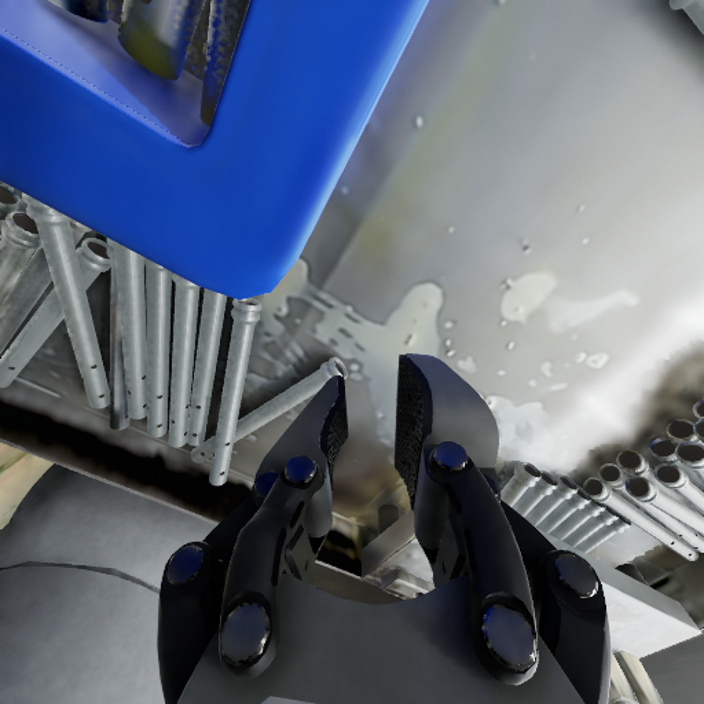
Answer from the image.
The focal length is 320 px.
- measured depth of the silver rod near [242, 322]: 169 mm
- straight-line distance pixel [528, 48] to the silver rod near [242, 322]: 170 mm
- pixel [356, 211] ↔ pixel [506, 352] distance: 117 mm
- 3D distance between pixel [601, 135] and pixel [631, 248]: 56 mm
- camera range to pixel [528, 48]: 127 mm
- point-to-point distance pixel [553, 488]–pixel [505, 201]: 188 mm
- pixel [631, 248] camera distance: 159 mm
